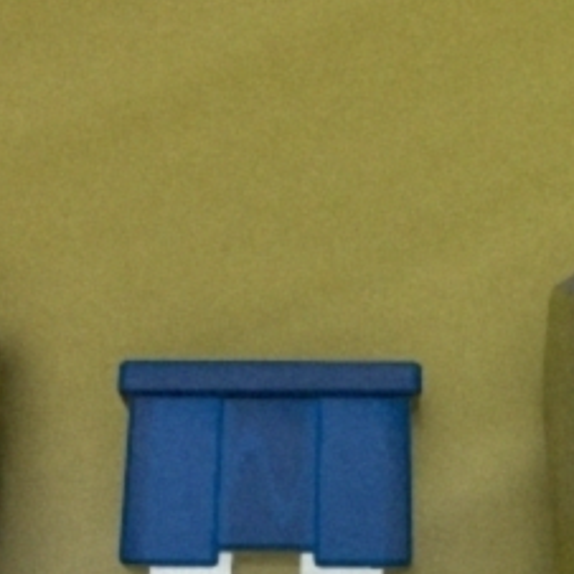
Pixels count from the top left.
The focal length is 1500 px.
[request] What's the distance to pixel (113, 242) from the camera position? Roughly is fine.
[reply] 11 cm
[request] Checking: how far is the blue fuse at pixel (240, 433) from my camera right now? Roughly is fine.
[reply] 10 cm
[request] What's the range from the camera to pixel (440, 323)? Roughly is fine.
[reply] 10 cm
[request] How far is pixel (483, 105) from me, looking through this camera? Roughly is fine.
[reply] 11 cm
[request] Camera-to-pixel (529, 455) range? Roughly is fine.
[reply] 10 cm
